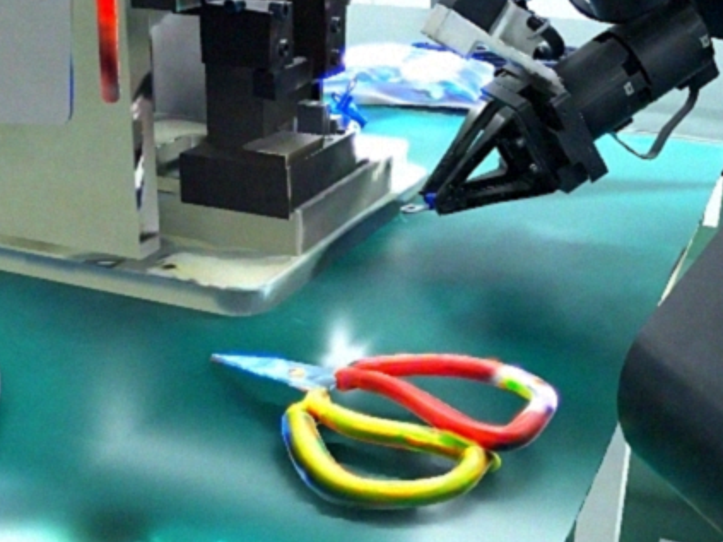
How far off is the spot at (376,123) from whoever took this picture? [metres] 1.071m
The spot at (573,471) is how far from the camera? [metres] 0.472m
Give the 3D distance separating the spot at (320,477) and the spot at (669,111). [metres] 0.822m
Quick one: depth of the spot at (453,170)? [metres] 0.712m
